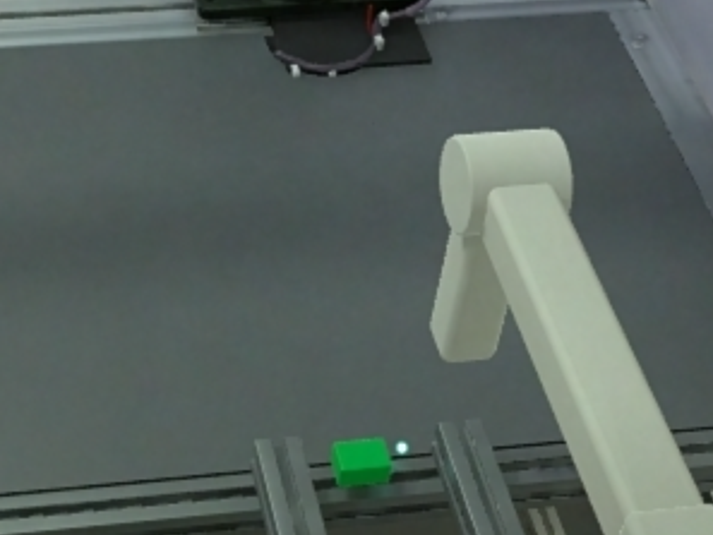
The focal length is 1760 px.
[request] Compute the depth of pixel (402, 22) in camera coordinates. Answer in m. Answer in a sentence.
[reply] It's roughly 1.49 m from the lens.
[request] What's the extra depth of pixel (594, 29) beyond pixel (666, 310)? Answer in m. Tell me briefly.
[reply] Around 0.22 m deeper.
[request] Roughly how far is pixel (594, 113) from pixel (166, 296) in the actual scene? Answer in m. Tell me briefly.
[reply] Close to 0.41 m.
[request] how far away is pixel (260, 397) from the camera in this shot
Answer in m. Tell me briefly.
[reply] Around 1.19 m.
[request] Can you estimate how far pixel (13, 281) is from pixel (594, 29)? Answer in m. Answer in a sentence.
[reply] It comes to 0.57 m.
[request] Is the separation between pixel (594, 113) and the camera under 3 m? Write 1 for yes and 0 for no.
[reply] 1
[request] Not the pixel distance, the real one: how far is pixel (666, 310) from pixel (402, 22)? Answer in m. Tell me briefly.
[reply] Roughly 0.35 m in a straight line.
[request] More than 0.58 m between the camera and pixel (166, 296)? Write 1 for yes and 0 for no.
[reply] 1
